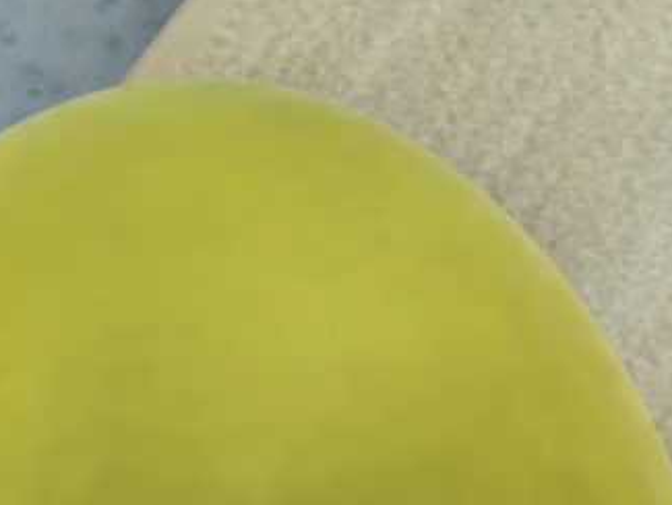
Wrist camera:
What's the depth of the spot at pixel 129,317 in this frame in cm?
roughly 9.1 cm

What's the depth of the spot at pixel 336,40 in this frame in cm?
roughly 17.8 cm

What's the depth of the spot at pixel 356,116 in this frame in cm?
roughly 11.2 cm

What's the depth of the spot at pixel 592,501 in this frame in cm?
roughly 9.4 cm

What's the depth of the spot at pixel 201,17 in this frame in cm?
roughly 17.9 cm

